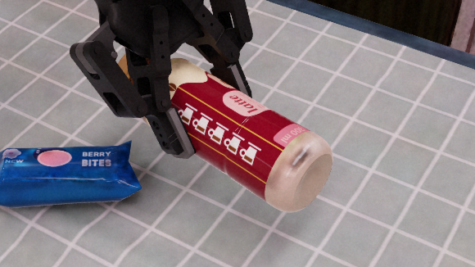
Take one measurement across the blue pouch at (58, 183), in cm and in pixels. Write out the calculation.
Actual size ≈ 4.5 cm
Endpoints: (56, 147), (60, 204)
Apparent size = √((60 - 56)² + (204 - 147)²) = 57 px
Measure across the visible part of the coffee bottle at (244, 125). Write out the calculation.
Actual size ≈ 5.3 cm
Endpoints: (220, 170), (258, 102)
Apparent size = √((258 - 220)² + (170 - 102)²) = 78 px
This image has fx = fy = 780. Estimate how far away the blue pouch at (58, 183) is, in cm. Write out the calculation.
Distance from the camera = focal length × actual size / apparent size = 780 × 4.5 / 57 = 61.6 cm
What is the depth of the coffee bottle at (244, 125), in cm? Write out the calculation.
Distance from the camera = focal length × actual size / apparent size = 780 × 5.3 / 78 = 53.0 cm
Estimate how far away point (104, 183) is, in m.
0.572
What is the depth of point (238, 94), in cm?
52.7
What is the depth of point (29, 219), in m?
0.579
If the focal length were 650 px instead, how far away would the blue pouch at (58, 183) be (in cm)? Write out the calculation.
Distance from the camera = focal length × actual size / apparent size = 650 × 4.5 / 57 = 51.3 cm
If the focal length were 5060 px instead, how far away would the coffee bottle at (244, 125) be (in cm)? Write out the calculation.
Distance from the camera = focal length × actual size / apparent size = 5060 × 5.3 / 78 = 343.8 cm
